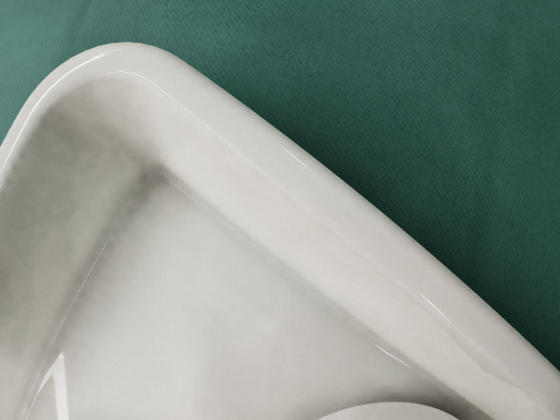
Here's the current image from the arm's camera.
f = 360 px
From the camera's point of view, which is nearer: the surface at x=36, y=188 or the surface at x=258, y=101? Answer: the surface at x=36, y=188
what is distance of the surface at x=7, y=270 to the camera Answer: 8.7 centimeters
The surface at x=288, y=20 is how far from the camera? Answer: 11.3 centimeters
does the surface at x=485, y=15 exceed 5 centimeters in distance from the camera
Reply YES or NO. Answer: YES
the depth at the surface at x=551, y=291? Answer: 10.3 centimeters
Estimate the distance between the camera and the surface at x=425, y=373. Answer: 10.4 centimeters
